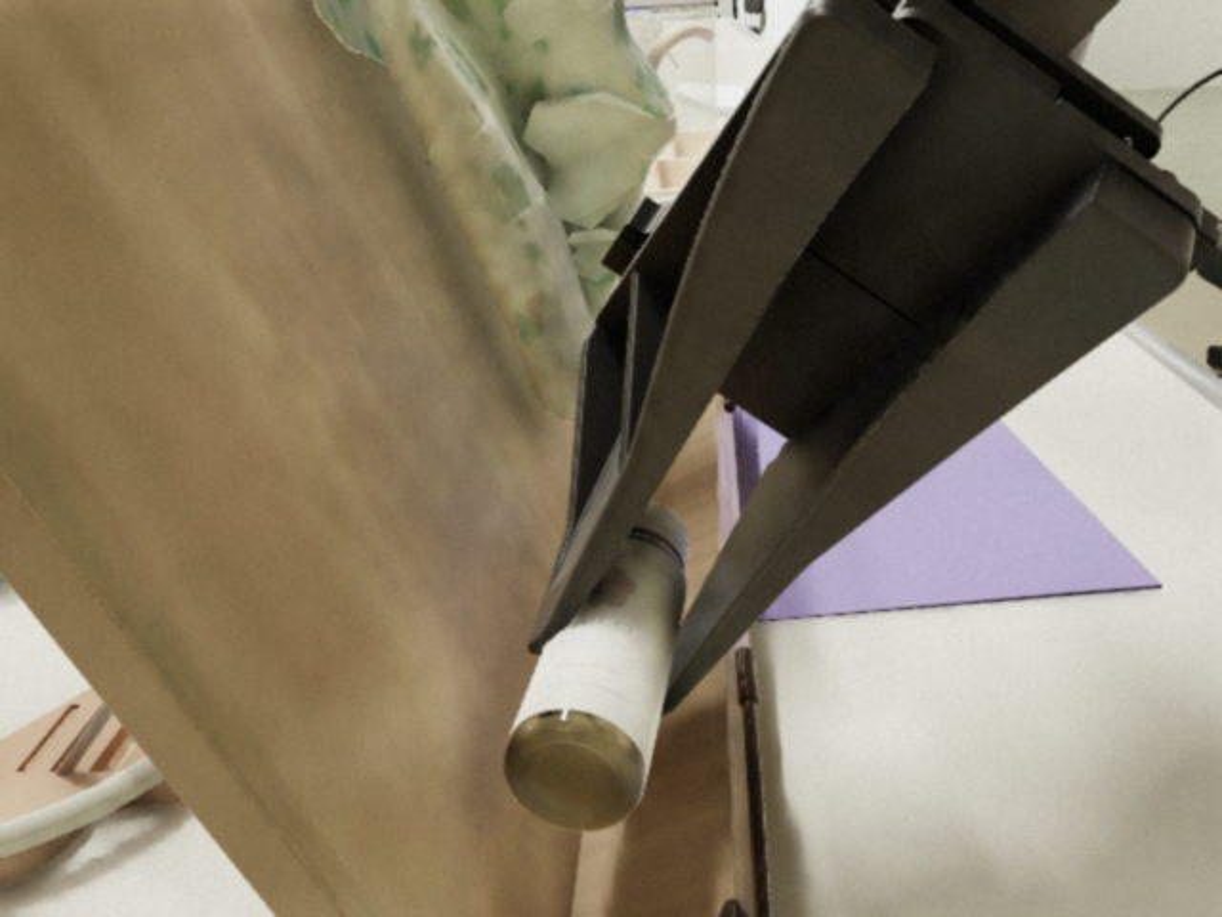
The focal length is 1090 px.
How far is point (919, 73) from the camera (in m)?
0.162
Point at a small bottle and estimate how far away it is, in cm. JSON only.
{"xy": [600, 768], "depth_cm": 17.5}
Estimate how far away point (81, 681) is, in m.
0.332
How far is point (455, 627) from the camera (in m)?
0.208
